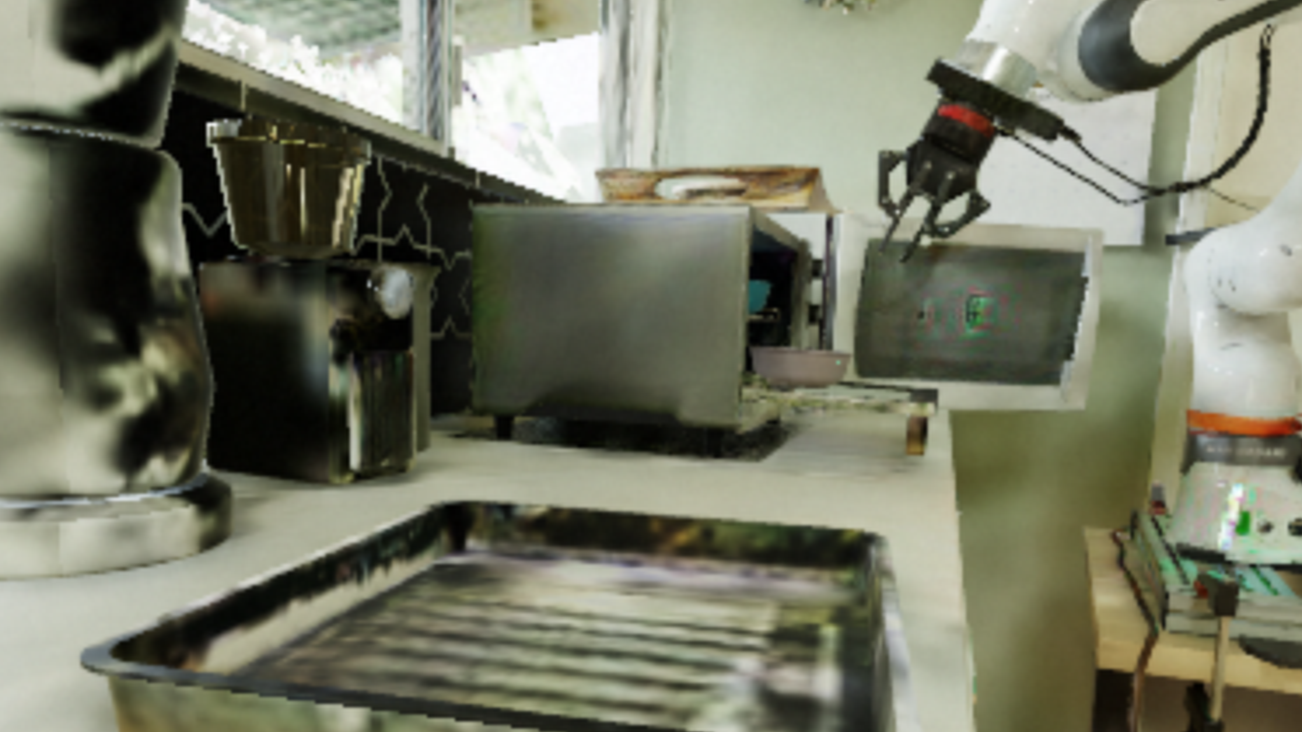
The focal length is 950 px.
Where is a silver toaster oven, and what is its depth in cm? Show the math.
Position in the image: (614, 373)
Edges: (692, 454), (711, 203)
Span in the image = sqrt((711 - 692)^2 + (454 - 203)^2) = 252 px
True span ≈ 27.0 cm
Depth = focal length * true span / span in the image = 950 * 27.0 / 252 = 101.8 cm
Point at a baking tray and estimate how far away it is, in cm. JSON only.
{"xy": [771, 639], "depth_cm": 41.1}
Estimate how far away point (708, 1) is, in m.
2.006
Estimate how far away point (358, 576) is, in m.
0.441
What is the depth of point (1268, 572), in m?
1.053
